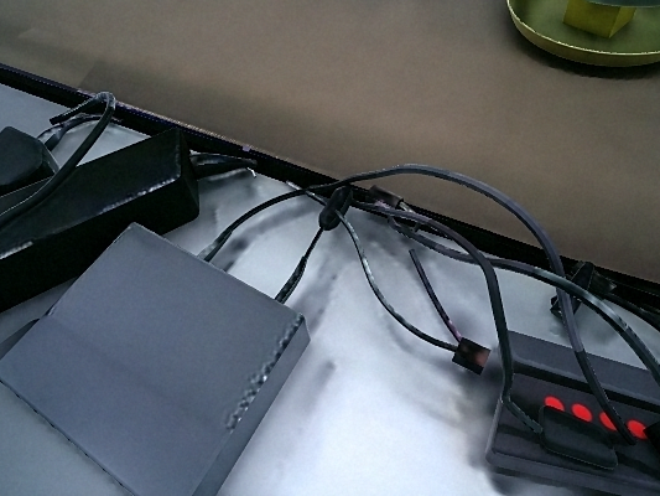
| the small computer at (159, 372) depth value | 27 centimeters |
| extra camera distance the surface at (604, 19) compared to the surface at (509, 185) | 9 centimeters |
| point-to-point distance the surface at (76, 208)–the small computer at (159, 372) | 14 centimeters |
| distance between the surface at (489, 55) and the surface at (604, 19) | 11 centimeters |
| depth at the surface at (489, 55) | 45 centimeters |
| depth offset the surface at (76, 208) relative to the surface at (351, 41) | -16 centimeters |
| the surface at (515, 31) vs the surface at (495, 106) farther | the surface at (515, 31) |
